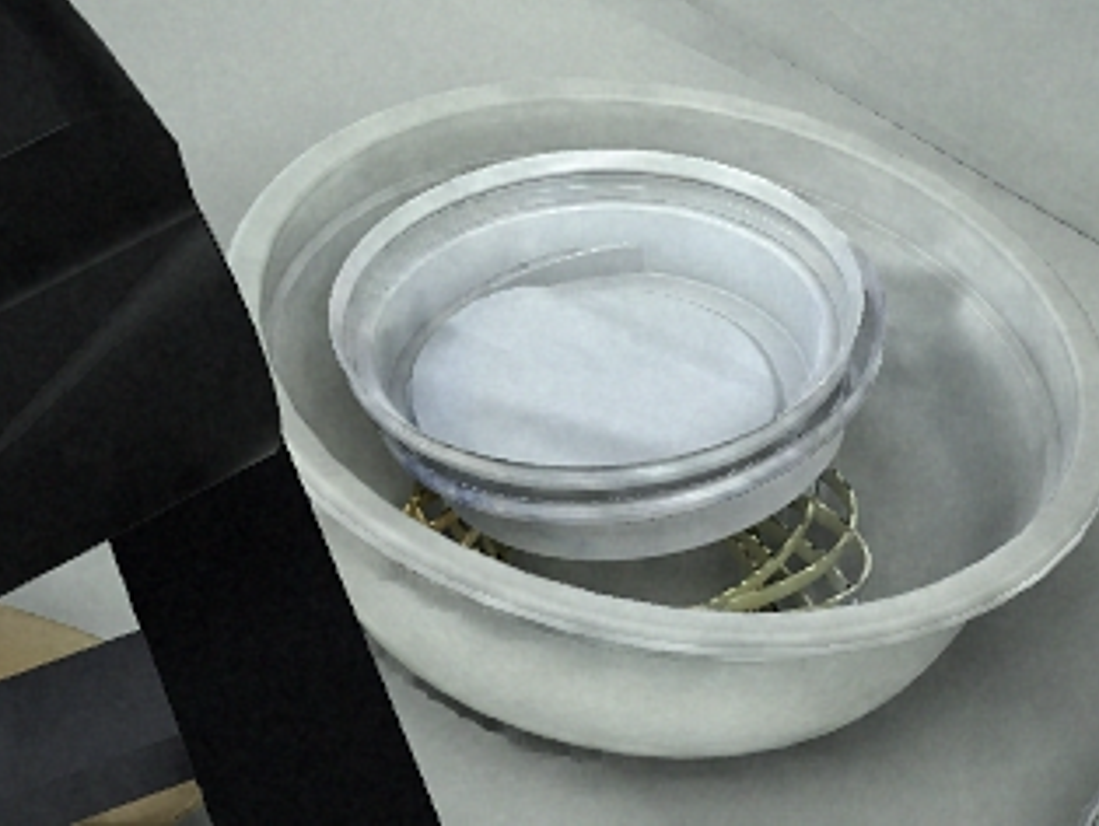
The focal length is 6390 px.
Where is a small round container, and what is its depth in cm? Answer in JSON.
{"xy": [523, 376], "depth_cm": 110.6}
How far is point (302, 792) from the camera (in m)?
0.76
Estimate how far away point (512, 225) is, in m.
1.13
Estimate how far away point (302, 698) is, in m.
0.77
